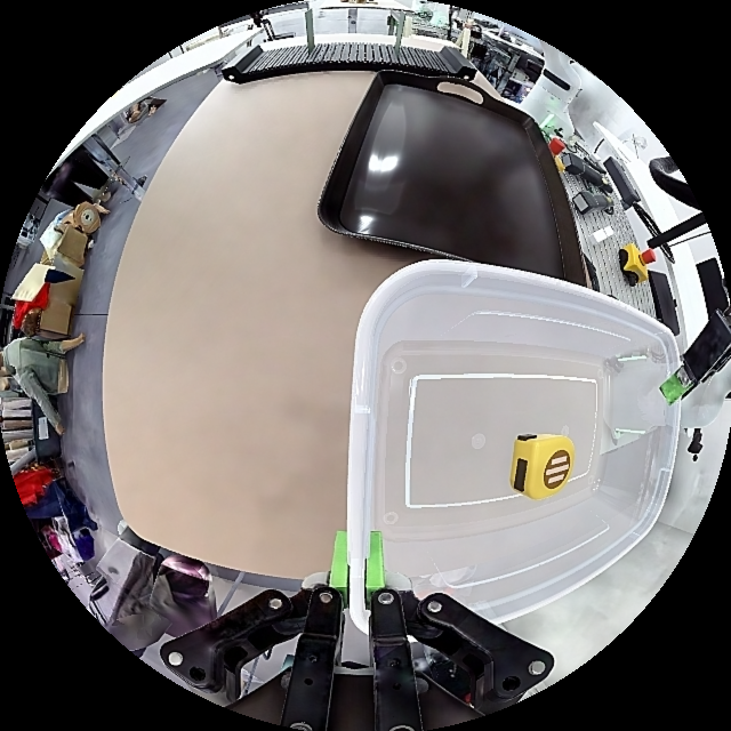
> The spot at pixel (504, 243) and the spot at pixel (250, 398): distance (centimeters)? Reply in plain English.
My estimate is 28.1 centimeters.
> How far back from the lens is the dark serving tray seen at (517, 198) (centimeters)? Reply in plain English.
The depth is 22.0 centimeters.
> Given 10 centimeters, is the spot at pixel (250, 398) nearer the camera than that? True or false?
false
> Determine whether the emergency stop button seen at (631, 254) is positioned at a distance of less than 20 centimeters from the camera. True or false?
false
